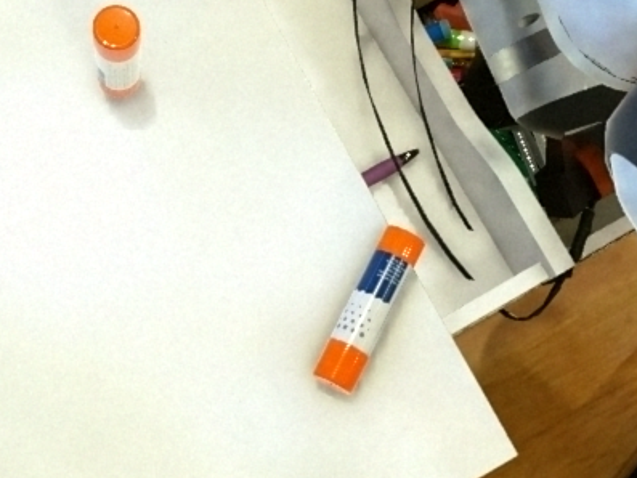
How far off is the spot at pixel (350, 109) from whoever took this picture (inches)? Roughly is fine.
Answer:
45 inches.
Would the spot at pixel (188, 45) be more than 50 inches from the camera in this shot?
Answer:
No.
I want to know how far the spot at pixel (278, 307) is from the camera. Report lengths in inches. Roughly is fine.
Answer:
38 inches.
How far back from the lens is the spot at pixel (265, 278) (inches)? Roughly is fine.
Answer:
38 inches.
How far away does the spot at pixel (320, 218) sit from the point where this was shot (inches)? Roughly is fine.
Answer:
38 inches.
